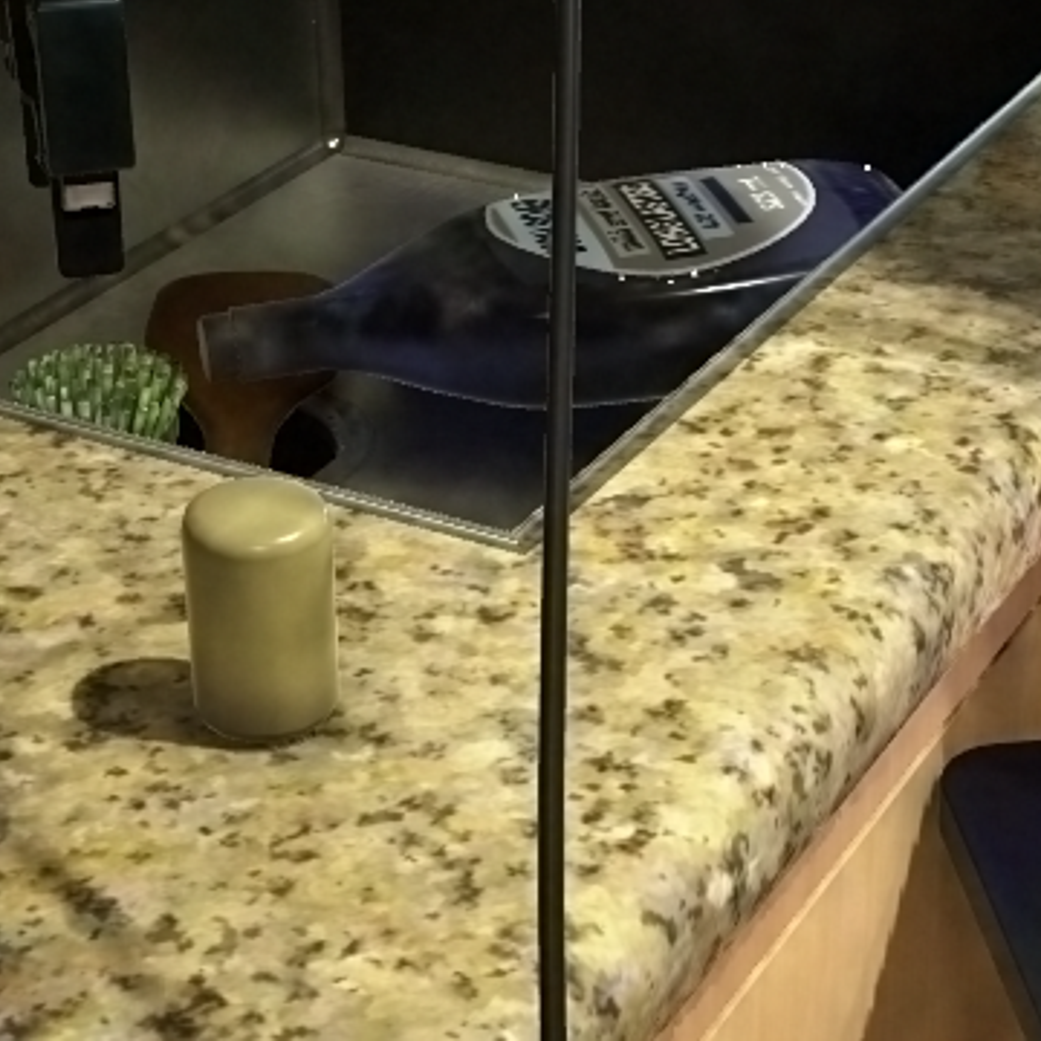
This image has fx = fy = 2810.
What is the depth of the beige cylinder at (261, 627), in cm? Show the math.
Physical size ~ 5.3 cm
Endpoints: (252, 477), (269, 742)
Apparent size = sqrt((269 - 252)**2 + (742 - 477)**2) = 266 px
Distance = focal length * physical size / apparent size = 2810 * 5.3 / 266 = 56.0 cm
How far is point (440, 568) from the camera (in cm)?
62.8
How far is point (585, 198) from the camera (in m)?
1.081
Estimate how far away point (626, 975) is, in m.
0.512
